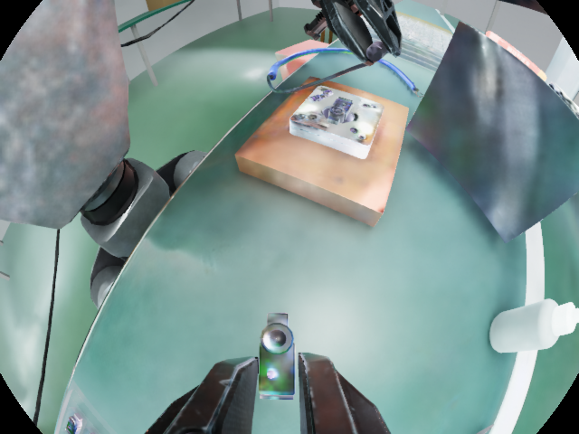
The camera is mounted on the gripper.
depth at the black cable seen at (314, 83) = 0.20 metres
farther target (the white squeeze bottle seen at (502, 334), the optical module seen at (276, 372)) = the white squeeze bottle
closest between the surface at (465, 155) and the surface at (203, 154) = the surface at (465, 155)
the electronic component seen at (338, 116) distance from lens = 0.16 metres
Euclidean distance the optical module seen at (276, 372) to the orange-brown square slab seen at (285, 160) = 0.14 metres
the orange-brown square slab seen at (285, 160) depth from viewpoint = 0.17 metres
proximity winner the surface at (512, 209) vs the surface at (296, 47) = the surface at (512, 209)
range to the surface at (336, 84) = 0.22 metres
